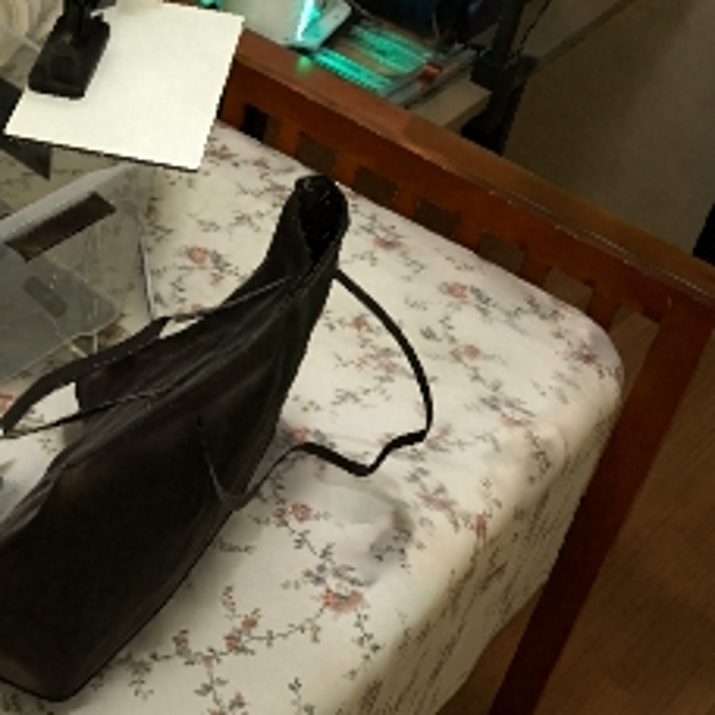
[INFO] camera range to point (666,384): 186 centimetres
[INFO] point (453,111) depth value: 210 centimetres
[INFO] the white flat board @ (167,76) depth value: 152 centimetres
